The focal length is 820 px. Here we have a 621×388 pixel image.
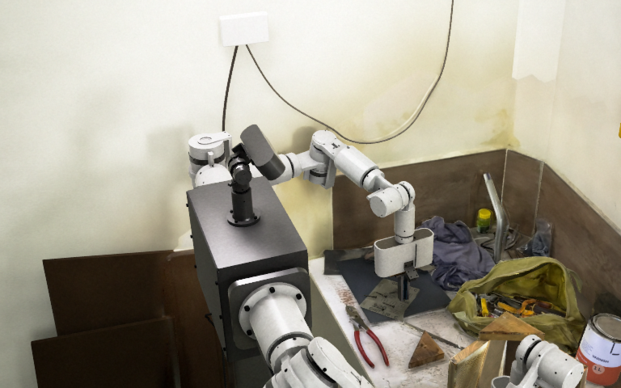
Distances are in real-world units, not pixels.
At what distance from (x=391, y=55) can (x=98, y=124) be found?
793 millimetres

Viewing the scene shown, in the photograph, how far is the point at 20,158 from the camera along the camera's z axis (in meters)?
2.103

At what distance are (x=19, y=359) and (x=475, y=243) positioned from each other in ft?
4.558

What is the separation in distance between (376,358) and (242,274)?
65.4 cm

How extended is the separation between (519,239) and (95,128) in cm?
128.8

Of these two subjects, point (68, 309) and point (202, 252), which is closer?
point (202, 252)

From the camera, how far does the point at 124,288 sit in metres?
2.336

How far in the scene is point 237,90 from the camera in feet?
7.077

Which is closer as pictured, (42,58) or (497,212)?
(42,58)

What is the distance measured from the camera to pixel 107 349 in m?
2.354

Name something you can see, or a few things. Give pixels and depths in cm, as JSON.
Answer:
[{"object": "bent metal tube", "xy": [495, 196], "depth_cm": 236.2}, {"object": "large dark grey sheet", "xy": [353, 269], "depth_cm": 238.2}, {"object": "brown triangular block", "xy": [420, 353], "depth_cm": 204.7}]

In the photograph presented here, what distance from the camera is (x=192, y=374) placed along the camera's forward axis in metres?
2.489

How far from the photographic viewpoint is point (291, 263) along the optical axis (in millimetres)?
1561

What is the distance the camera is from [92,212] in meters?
2.229

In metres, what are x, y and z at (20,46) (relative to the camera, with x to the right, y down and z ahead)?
(-0.691, -0.352, 1.964)

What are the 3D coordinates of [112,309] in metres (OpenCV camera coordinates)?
(-0.564, 0.329, 2.351)

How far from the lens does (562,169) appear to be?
2292 millimetres

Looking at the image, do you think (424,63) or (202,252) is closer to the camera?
(202,252)
